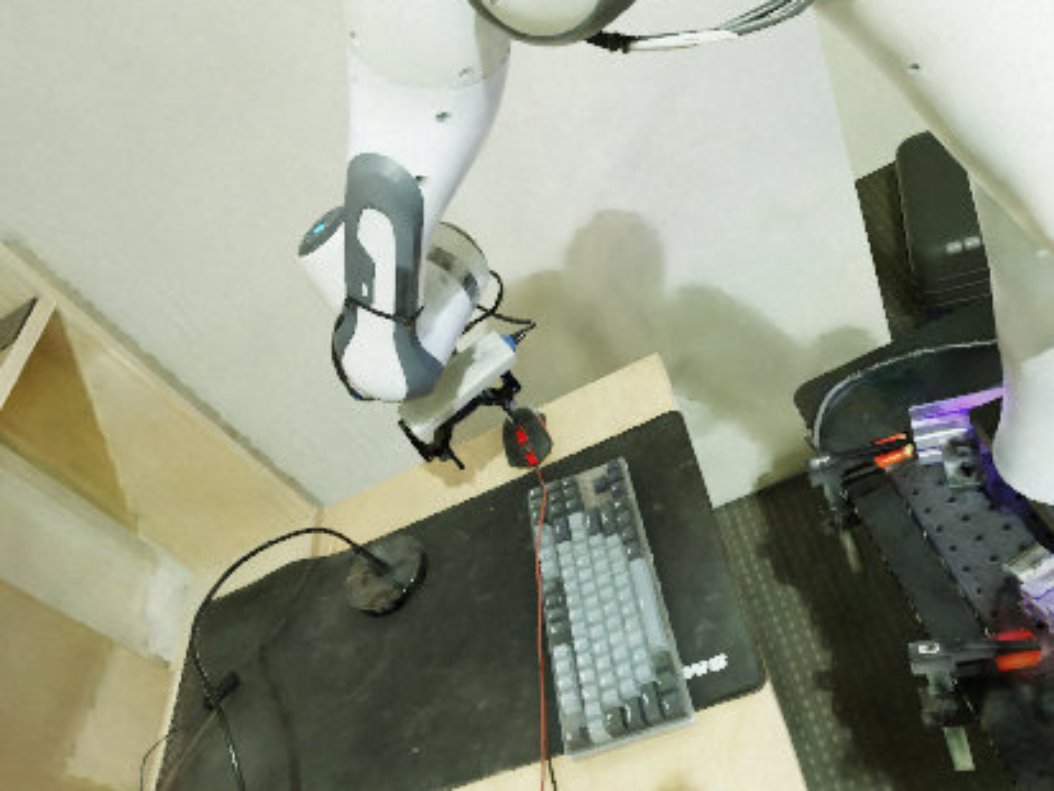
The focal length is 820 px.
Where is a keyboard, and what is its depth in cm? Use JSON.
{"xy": [595, 677], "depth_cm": 82.4}
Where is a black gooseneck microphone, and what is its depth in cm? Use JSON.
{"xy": [407, 575], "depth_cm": 106.6}
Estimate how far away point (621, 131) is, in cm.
123.5
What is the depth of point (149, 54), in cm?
109.8
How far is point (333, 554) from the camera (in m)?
1.19
